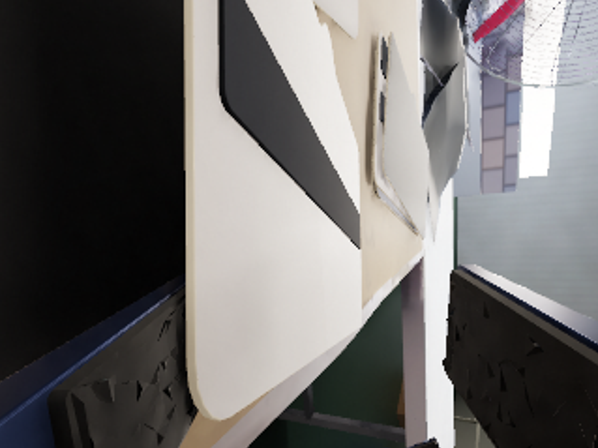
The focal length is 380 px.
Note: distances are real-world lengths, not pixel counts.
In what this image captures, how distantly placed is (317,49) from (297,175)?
0.088 m

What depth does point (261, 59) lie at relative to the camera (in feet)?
0.363

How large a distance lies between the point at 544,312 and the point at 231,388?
2.39 inches

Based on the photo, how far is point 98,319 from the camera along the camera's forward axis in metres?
0.112

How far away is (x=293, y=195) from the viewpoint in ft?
0.451

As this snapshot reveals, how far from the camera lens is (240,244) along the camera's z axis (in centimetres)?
9.0

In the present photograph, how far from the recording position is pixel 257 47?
10.9 cm

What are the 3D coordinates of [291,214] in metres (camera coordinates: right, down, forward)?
(-0.002, 0.000, 0.133)

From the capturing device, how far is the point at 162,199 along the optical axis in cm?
14.3

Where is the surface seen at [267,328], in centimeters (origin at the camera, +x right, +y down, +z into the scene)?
(-0.8, 3.1, 10.1)

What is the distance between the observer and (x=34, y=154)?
106mm

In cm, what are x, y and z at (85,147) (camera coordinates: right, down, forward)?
(-6.2, -2.0, 11.9)

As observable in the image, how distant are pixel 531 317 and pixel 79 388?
5.8 centimetres

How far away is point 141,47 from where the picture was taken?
146 mm

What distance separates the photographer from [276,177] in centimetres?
12.0

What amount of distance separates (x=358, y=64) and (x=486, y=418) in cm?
37.7
